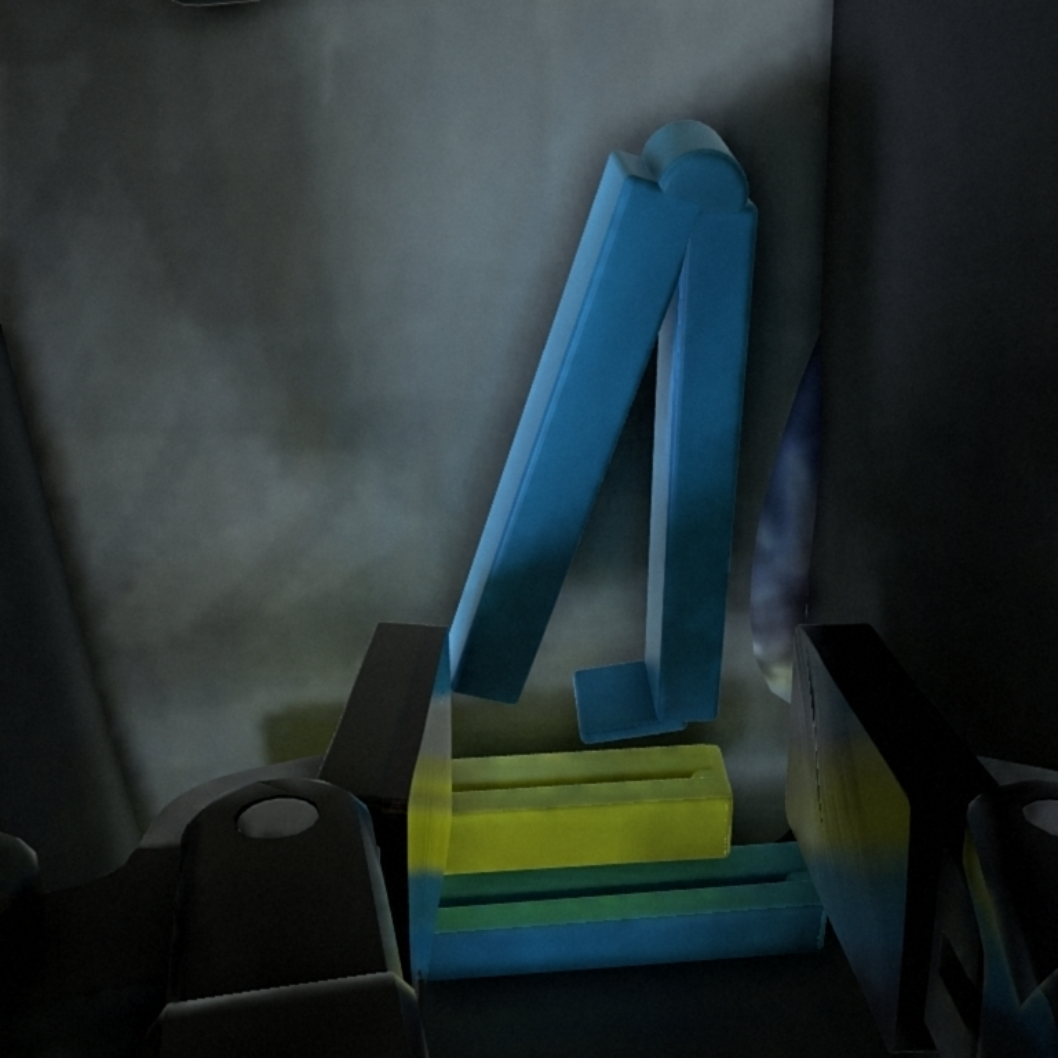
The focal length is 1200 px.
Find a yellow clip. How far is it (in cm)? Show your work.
Location: (602, 830)
Edge pixels: (583, 752), (590, 864)
Apparent span = sqrt((590 - 583)^2 + (864 - 752)^2) = 112 px
Actual span: about 1.3 cm
Depth = focal length * actual span / apparent span = 1200 * 1.3 / 112 = 13.9 cm
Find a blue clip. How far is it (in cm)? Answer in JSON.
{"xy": [674, 250], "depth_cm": 10.2}
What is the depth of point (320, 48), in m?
0.111
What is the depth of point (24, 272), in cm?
12.2
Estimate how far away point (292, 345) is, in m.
0.125
